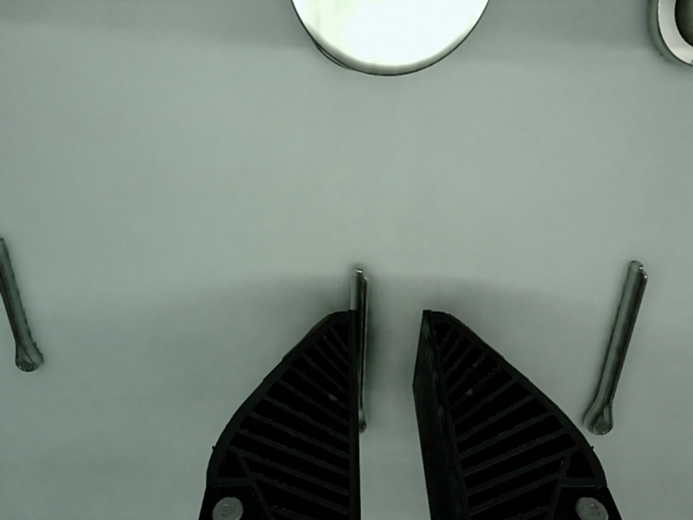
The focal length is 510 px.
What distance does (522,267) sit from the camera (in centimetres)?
13.0

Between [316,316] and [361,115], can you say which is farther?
[316,316]

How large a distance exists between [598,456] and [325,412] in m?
0.11

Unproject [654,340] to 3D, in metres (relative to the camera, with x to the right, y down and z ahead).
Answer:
(0.084, 0.022, 0.139)

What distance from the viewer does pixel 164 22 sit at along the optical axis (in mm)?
107

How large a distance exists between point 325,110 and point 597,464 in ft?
0.28

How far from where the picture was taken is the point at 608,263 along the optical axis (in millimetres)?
129

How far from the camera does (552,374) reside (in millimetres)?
143

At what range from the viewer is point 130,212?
0.12 metres

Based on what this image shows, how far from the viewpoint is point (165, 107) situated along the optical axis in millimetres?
114

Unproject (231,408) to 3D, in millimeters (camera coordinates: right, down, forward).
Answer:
(-33, 43, 148)

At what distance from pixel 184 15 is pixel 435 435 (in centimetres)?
9.8

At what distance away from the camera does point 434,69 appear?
0.363 ft

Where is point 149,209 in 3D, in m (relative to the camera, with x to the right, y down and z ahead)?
(-0.048, -0.012, 0.124)

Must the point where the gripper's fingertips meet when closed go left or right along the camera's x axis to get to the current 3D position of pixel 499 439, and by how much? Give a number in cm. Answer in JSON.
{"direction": "right", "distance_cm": 2.2}

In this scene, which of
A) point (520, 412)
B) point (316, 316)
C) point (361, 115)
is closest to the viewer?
point (520, 412)

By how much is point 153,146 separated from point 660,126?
0.12 m

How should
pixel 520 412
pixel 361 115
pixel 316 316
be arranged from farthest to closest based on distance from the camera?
pixel 316 316
pixel 361 115
pixel 520 412

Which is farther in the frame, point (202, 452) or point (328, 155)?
point (202, 452)

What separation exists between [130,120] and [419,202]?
69 millimetres

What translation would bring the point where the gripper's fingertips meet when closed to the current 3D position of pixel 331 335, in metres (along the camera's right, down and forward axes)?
(-0.007, -0.006, -0.014)

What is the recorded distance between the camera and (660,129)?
116 mm

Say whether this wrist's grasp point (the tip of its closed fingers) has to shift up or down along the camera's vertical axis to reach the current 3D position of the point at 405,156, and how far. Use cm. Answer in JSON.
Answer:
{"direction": "up", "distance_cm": 4.6}

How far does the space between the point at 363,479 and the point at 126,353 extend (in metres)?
0.08

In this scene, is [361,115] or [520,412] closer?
[520,412]

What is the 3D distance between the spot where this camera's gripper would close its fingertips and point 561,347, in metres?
0.06

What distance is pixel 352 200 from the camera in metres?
0.12
